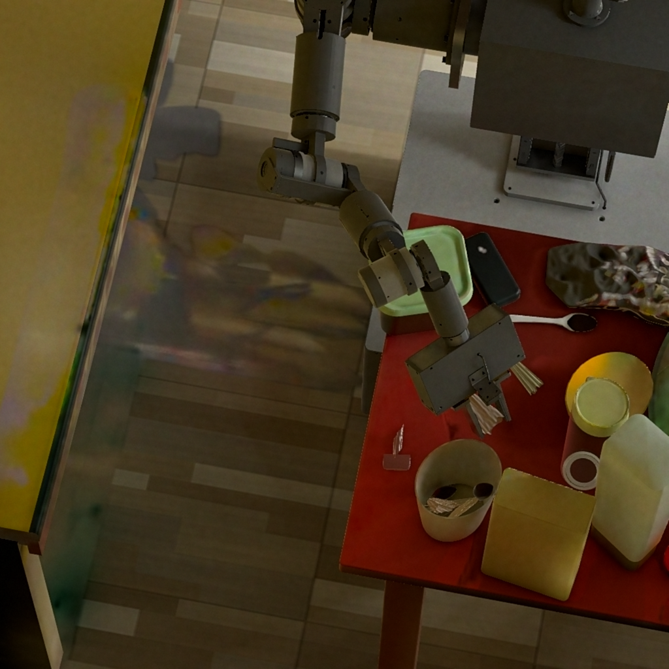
How much distance lies between the yellow carton at (531, 507) and the white spoon at (585, 320), point to point (cm)?
49
Need depth of the surface at (206, 378) from the camera. I need it in cm.
472
Range to the white spoon at (585, 320) (cm)?
386
is the yellow carton at (531, 507) further away than 250 centimetres from cam
(Y/N)
Y
Out of the surface at (306, 453) and the surface at (442, 342), which is closer in?
surface at (442, 342)
Calculate the distance from the surface at (32, 500) to the surface at (206, 378). I need it in cm.
92
Tell me the distance between the surface at (245, 334) and the surface at (306, 453). I need it in cm.
27
How far is it from the surface at (442, 342) over to the surface at (215, 641) (cm)?
110
